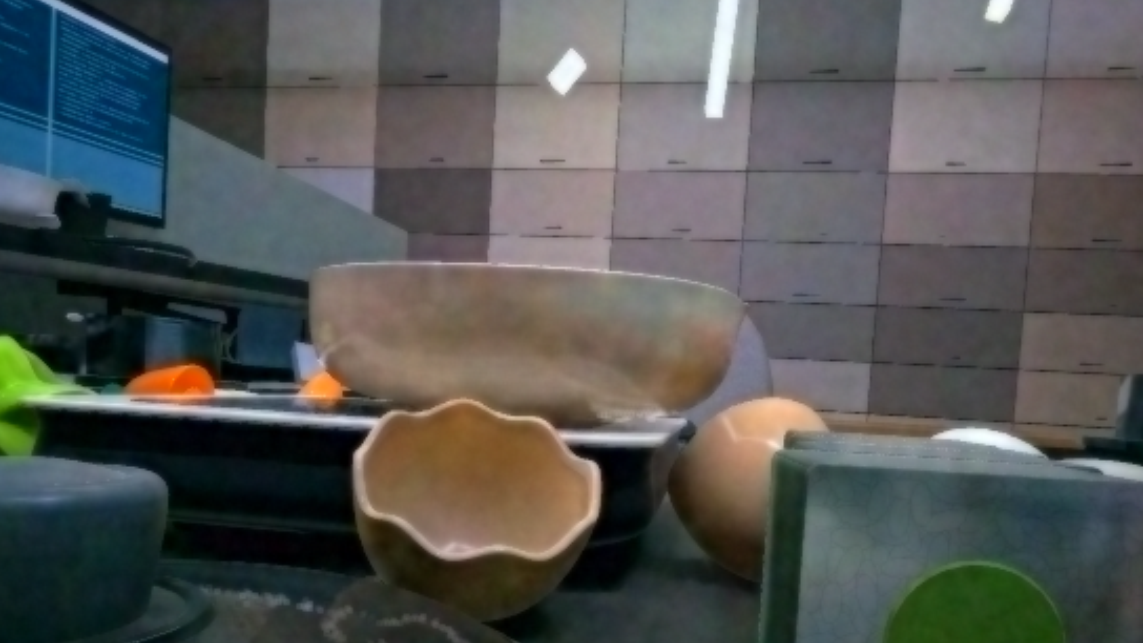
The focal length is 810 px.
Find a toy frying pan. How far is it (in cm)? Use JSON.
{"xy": [465, 316], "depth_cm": 17.1}
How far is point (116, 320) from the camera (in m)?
0.760
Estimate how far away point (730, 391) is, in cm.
112.7
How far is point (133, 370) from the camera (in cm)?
76.0
